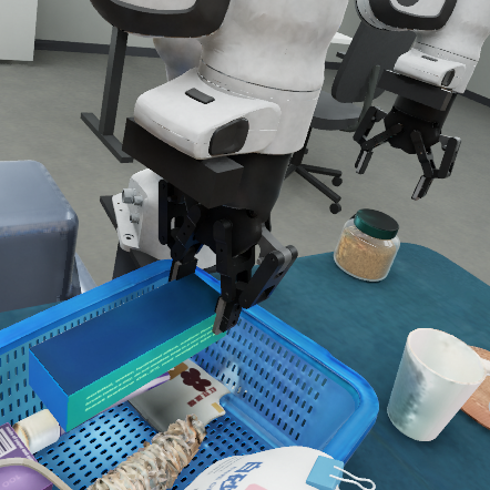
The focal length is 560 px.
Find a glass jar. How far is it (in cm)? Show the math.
Pixel: (360, 255)
Opposite edges: (339, 237), (392, 264)
Span in the image = √((392 - 339)² + (264 - 237)²) = 59 px
True span ≈ 9.0 cm
Distance = focal length · true span / span in the image = 560 · 9.0 / 59 = 85.4 cm
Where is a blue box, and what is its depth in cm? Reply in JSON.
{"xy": [94, 354], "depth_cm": 39.9}
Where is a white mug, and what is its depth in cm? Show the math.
Pixel: (438, 361)
Opposite edges: (439, 433), (465, 343)
Span in the image = √((465 - 439)² + (433 - 343)²) = 94 px
True span ≈ 9.9 cm
Distance = focal length · true span / span in the image = 560 · 9.9 / 94 = 59.0 cm
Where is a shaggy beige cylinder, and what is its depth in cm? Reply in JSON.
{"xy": [150, 472], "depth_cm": 45.2}
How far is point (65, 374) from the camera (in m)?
0.38
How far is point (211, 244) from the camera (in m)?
0.45
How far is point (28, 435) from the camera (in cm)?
47.2
